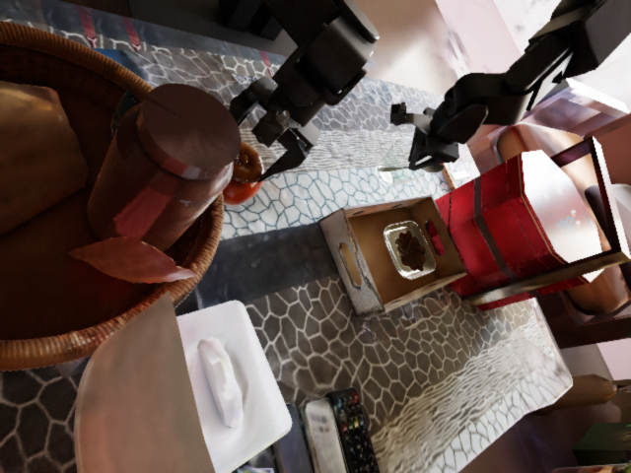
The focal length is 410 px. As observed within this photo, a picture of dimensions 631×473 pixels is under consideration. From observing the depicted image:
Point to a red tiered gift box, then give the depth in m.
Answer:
[524, 214], 0.699 m

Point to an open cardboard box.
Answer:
(348, 252)

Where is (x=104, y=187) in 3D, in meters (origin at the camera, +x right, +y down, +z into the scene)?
(-0.204, -0.047, 0.394)

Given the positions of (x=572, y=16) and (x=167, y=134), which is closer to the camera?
(x=167, y=134)

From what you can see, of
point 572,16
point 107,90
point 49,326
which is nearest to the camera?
point 49,326

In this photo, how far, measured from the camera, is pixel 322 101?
48.0cm

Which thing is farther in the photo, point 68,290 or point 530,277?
point 530,277

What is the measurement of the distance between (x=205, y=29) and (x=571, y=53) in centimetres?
76.8

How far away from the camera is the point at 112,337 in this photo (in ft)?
1.036

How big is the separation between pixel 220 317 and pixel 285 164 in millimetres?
206

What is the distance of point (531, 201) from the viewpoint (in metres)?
0.697

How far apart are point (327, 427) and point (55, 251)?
38.7cm

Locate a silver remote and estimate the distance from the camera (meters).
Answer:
(326, 450), 0.519 meters

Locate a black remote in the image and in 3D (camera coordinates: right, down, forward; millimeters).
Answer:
(350, 414), at (48, 243, 557)

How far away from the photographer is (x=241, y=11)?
97.9 cm

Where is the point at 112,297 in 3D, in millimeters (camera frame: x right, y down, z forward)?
(-223, 67, 449)

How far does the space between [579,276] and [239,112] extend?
2.065 feet

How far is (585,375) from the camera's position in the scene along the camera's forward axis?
1.510 meters

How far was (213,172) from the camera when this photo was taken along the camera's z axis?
355mm

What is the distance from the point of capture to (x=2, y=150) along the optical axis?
0.406 m

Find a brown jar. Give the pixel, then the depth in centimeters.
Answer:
(132, 194), 36.6 centimeters

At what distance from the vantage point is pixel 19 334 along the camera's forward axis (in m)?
0.388
